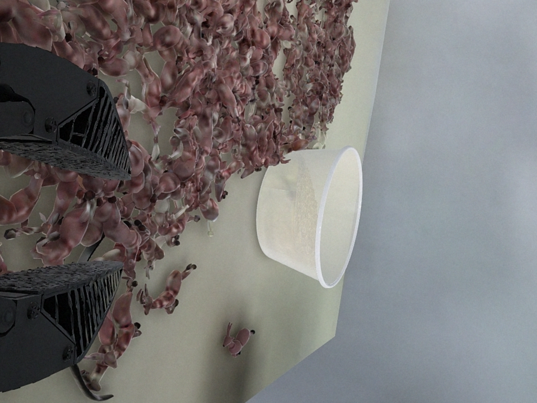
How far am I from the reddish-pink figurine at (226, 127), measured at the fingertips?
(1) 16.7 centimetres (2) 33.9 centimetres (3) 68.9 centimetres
(1)
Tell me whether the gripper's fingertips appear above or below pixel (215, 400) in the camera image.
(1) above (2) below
(1)
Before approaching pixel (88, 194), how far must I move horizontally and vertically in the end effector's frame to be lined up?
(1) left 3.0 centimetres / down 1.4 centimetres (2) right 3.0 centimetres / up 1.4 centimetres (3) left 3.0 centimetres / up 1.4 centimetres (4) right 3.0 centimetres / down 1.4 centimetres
(3)
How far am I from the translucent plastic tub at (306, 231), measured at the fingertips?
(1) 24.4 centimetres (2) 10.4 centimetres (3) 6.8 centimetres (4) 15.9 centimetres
(1)
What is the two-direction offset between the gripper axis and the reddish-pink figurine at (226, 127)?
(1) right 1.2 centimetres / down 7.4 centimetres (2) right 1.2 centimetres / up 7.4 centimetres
(2)
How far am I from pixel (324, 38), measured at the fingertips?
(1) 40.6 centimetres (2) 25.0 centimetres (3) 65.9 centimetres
(1)
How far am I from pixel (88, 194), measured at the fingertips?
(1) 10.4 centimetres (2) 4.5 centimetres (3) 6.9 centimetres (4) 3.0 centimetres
(2)
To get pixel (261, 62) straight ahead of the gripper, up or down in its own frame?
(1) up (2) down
(1)
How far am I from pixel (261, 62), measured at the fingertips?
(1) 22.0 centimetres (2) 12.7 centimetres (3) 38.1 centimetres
(1)
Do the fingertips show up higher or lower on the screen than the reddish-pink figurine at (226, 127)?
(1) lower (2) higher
(1)
